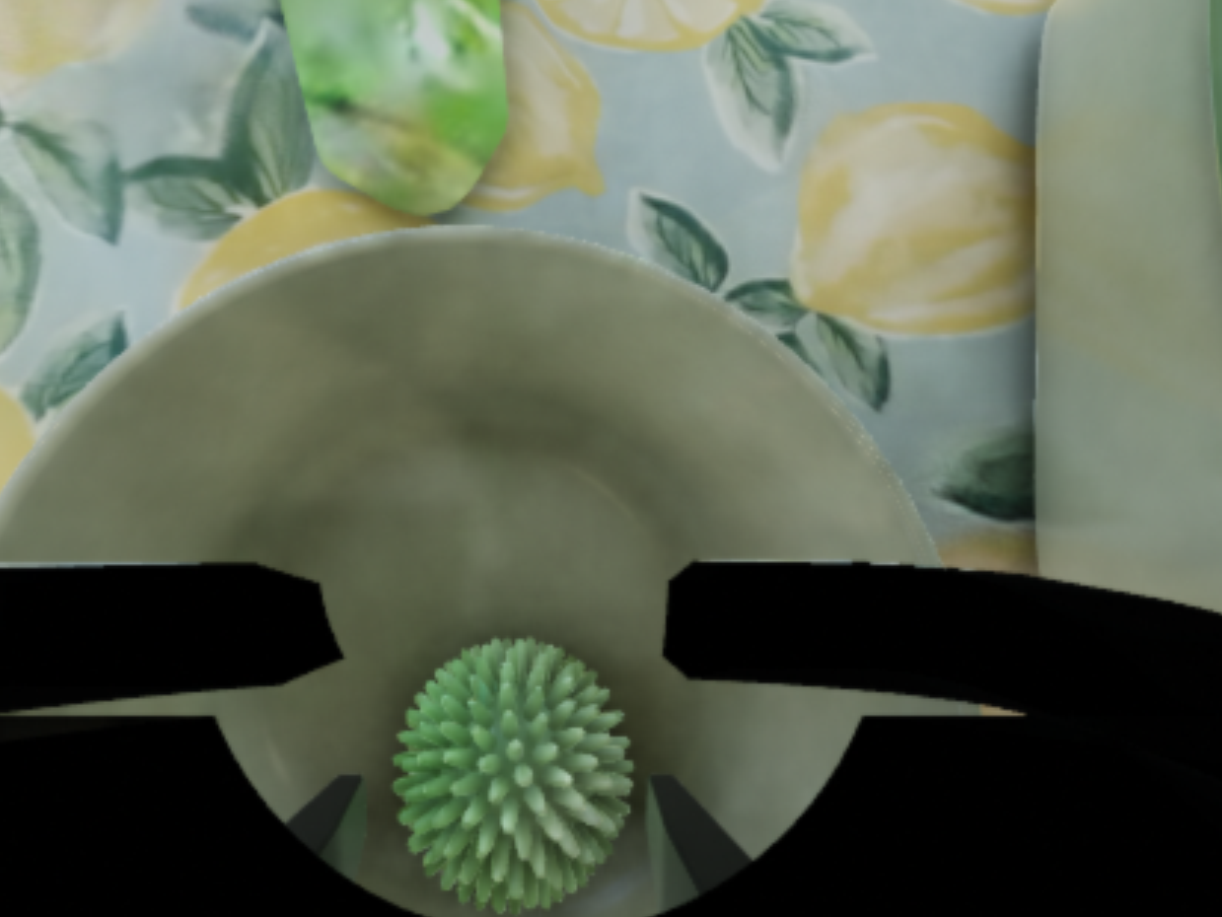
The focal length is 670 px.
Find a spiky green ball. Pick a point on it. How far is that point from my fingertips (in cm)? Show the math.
Where the fingertips would meet: at (506, 803), depth ~ 11.0 cm
Spiky green ball: at (507, 776), depth ~ 11.2 cm
Ahead = object depth - fingertip depth = 11.2 - 11.0 = 0.2 cm
Right of the fingertips ~ 0.0 cm
Down from the fingertips ~ -0.3 cm
Distance = sqrt(ahead**2 + right**2 + down**2) = sqrt(0.2**2 + 0.0**2 + (-0.3)**2) = 0.4 cm
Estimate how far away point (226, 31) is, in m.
0.19
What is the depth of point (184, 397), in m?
0.11
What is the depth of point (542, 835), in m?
0.11
